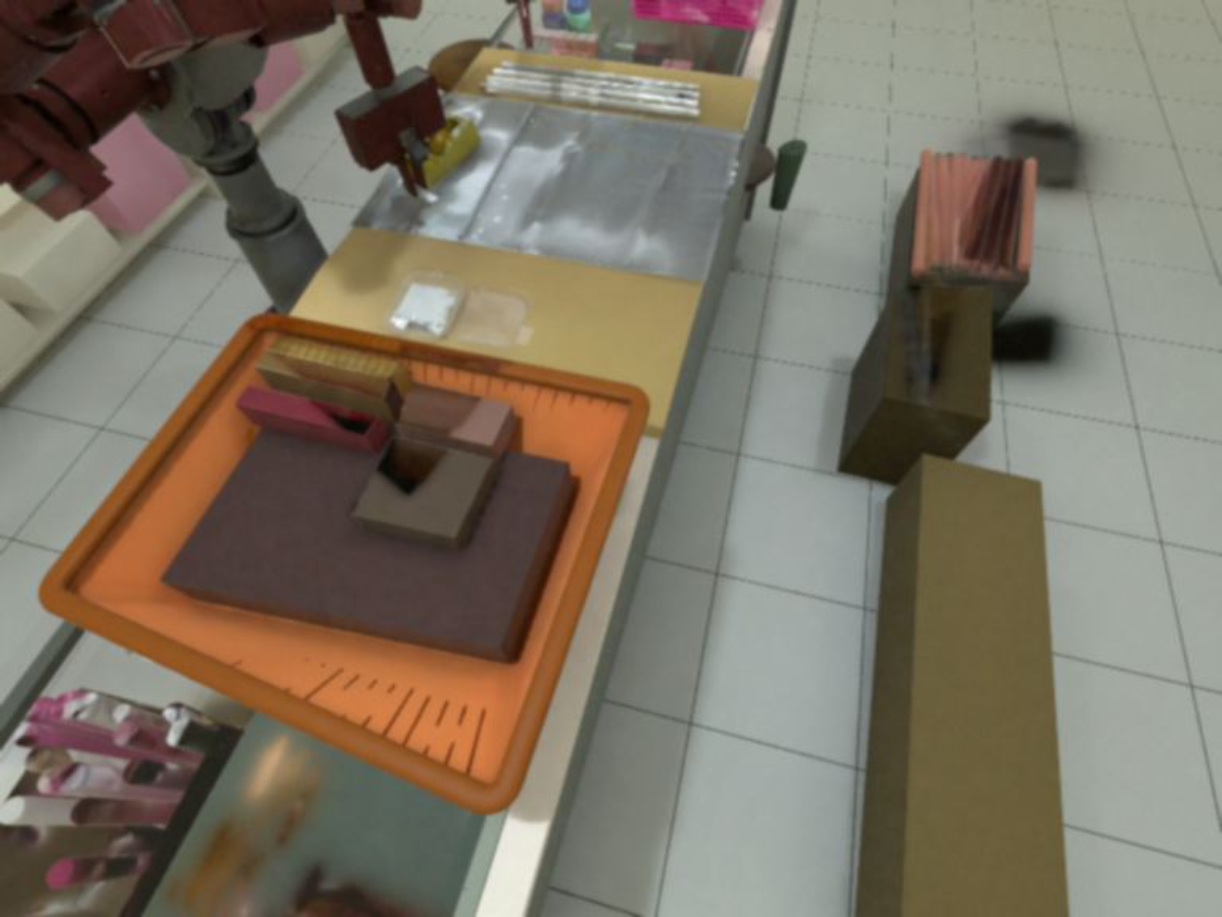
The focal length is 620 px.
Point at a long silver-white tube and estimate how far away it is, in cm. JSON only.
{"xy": [614, 105], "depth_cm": 127.9}
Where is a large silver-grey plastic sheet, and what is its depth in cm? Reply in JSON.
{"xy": [449, 214], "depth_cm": 111.8}
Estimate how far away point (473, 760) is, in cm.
56.8
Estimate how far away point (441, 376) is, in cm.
79.5
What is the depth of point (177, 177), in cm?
231.5
